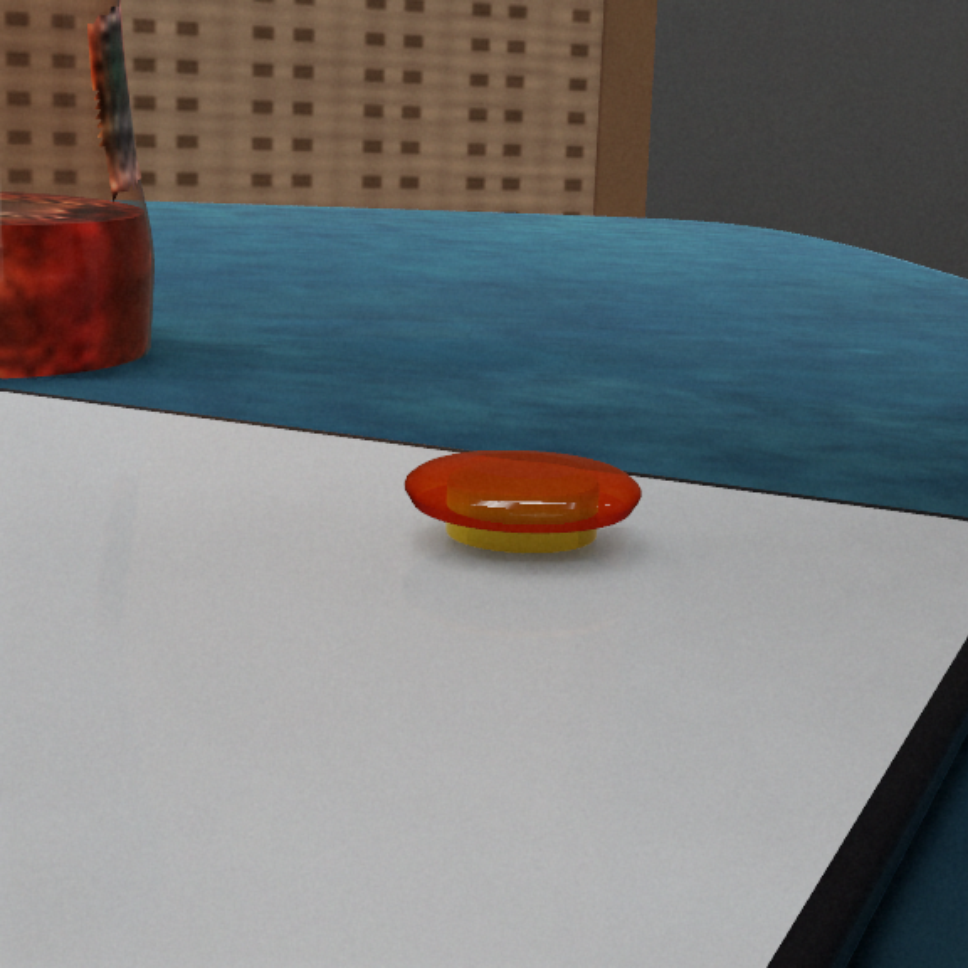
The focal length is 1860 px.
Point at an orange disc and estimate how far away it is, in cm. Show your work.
Location: (473, 506)
Edge pixels: (412, 501), (638, 501)
Apparent span = 638 - 412 = 226 px
Actual span: about 2.7 cm
Depth = focal length * actual span / apparent span = 1860 * 2.7 / 226 = 22.2 cm
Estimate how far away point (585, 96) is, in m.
1.069
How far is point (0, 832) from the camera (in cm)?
13.9
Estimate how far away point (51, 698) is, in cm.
16.7
